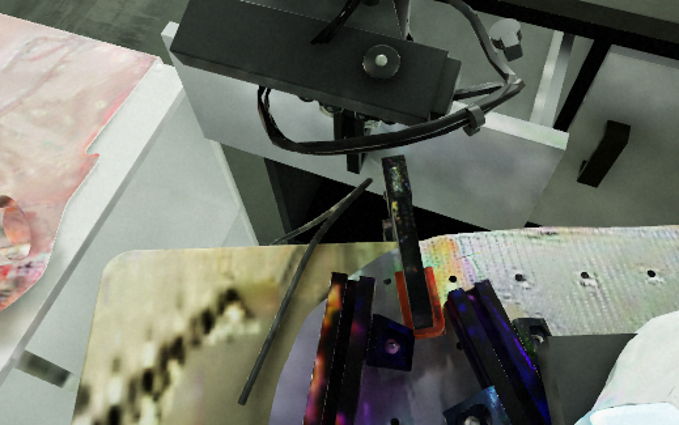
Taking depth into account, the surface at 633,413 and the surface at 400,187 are 17.2 cm apart.
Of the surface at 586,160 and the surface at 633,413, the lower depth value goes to the surface at 633,413.
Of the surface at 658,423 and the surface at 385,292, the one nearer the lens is the surface at 658,423.
